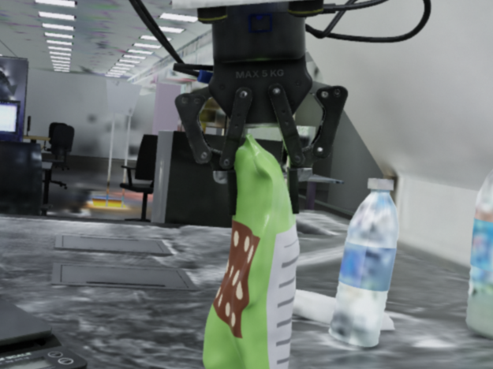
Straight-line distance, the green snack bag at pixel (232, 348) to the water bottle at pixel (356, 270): 34.5 cm.
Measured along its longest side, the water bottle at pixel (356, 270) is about 19.8 cm.
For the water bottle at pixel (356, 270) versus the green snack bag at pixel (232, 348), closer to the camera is the green snack bag.
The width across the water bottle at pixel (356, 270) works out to 6.2 cm.
